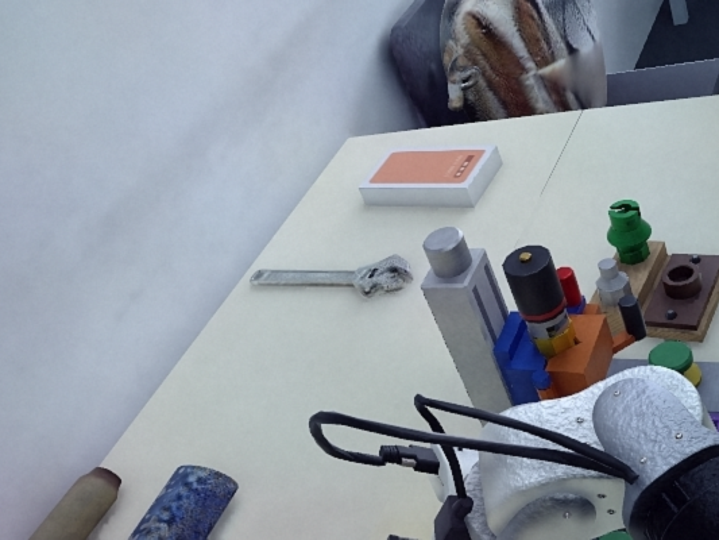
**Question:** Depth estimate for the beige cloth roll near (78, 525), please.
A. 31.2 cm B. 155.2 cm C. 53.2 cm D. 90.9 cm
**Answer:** D.

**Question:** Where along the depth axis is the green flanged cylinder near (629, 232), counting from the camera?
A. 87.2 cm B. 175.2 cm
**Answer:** A.

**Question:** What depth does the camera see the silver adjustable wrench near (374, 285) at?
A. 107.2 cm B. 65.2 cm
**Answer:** A.

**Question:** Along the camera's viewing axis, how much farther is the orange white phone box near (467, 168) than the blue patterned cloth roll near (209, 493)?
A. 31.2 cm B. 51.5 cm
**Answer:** A.

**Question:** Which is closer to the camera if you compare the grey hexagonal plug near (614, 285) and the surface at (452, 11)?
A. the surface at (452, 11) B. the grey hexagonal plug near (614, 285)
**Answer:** B.

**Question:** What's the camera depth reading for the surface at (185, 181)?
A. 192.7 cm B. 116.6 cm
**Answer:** B.

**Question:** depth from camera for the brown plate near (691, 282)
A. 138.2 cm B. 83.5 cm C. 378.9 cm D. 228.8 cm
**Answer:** B.

